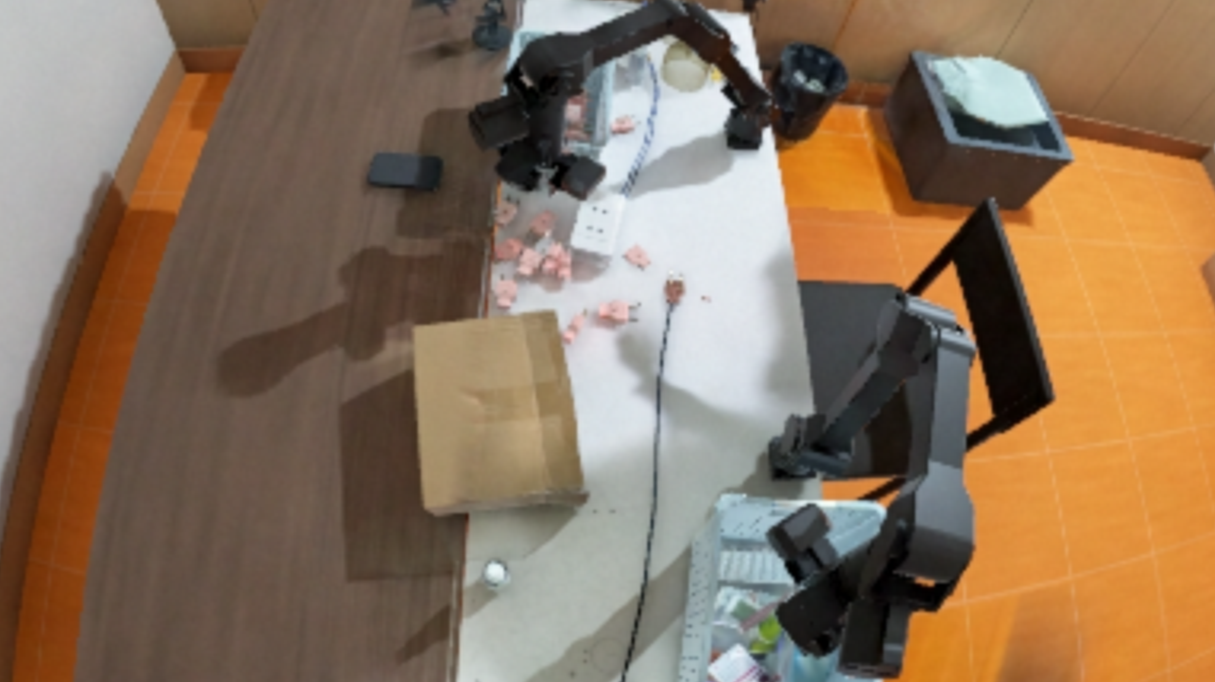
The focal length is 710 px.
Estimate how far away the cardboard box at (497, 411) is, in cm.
92.1
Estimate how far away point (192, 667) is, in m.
0.742
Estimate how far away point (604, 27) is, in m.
0.877
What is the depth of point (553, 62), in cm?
83.5
